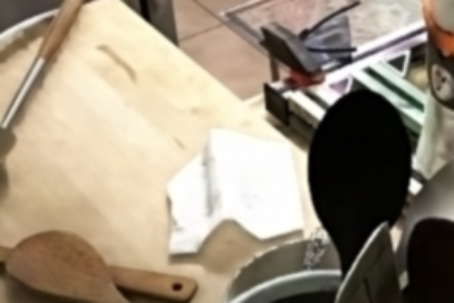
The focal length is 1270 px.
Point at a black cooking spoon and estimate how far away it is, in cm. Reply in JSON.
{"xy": [351, 160], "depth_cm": 77.8}
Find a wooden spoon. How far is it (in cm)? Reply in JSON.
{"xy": [43, 270], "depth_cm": 104.7}
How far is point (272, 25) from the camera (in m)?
1.365
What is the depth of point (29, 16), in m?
1.650
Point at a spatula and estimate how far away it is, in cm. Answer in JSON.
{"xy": [366, 299], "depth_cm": 63.6}
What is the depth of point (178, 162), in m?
1.185
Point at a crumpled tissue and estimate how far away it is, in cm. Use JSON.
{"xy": [227, 159], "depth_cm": 113.7}
